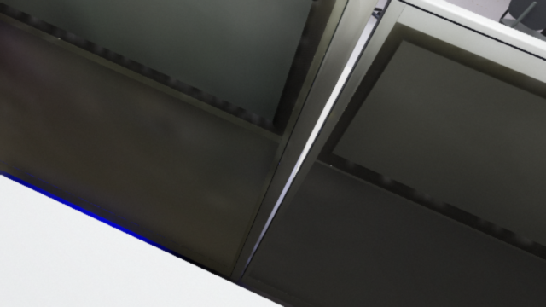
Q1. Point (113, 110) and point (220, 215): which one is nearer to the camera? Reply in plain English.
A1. Point (113, 110) is nearer the lens.

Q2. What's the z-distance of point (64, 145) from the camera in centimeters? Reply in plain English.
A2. Around 90 centimetres.

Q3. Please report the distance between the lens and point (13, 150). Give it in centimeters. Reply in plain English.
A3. Estimated at 107 centimetres.

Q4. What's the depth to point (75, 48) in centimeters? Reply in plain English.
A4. The depth is 58 centimetres.

